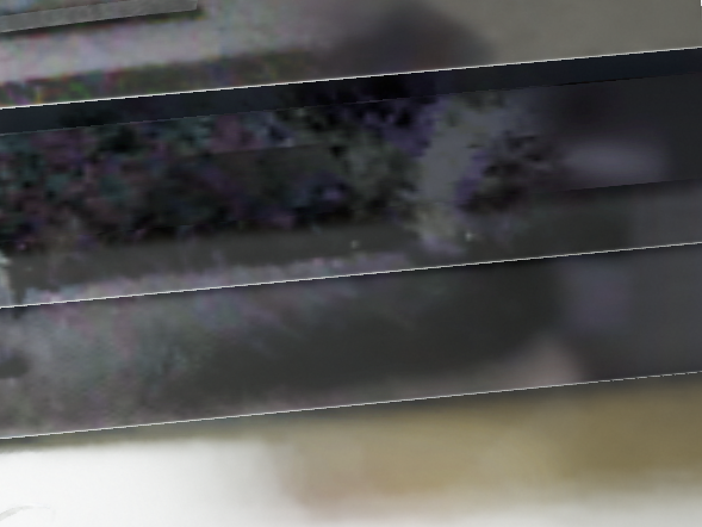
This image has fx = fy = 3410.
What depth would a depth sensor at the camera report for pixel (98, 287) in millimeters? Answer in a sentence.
Looking through the camera, pixel (98, 287) is about 797 mm away.
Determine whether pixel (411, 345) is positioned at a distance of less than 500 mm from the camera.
nope
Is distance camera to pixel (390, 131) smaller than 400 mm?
nope
